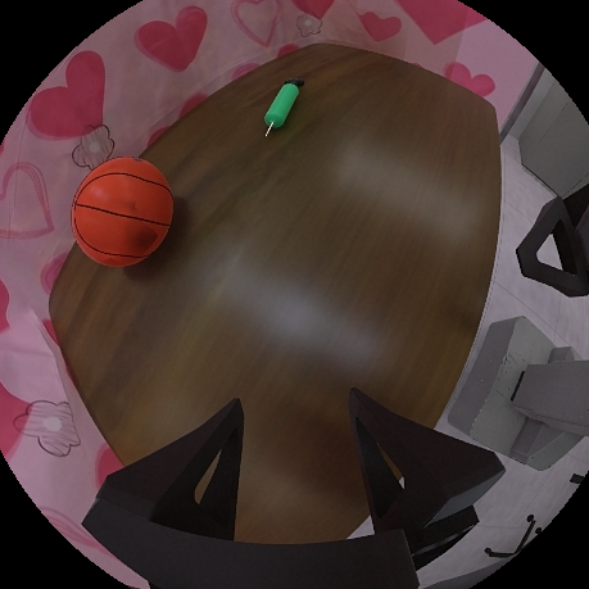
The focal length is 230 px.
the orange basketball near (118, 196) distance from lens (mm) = 156
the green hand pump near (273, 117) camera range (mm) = 257
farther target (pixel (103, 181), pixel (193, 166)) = pixel (193, 166)
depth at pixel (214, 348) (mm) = 218
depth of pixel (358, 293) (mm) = 209
